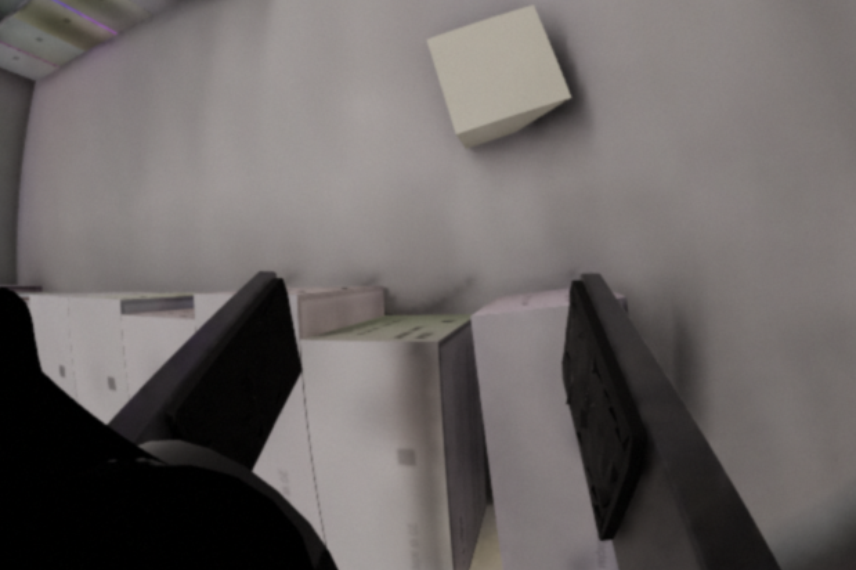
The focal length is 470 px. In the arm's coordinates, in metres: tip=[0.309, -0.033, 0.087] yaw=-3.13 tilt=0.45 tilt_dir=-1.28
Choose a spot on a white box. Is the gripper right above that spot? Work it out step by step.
White box: pixel (372, 408)
Going straight down, the gripper lands at: (488, 296)
Gap right in the picture ≈ -0.024 m
Gap up in the picture ≈ -0.029 m
Picture right, in the arm's axes = (cos(yaw), sin(yaw)) = (cos(-3.13), sin(-3.13)) = (-1.000, -0.012)
Picture up, in the arm's axes = (-sin(yaw), cos(yaw)) = (0.012, -1.000)
Move = gap right × picture right + gap up × picture up = -0.024 × (-1.000, -0.012) + (-0.029) × (0.012, -1.000) = (0.024, 0.029) m
Goal = tip + move = (0.309, -0.033) + (0.024, 0.029) = (0.333, -0.004) m
Length of the move = √(0.024² + 0.029²) = 0.038 m
Lined up (within 0.02 m)? 0.038 ≥ 0.02, so no
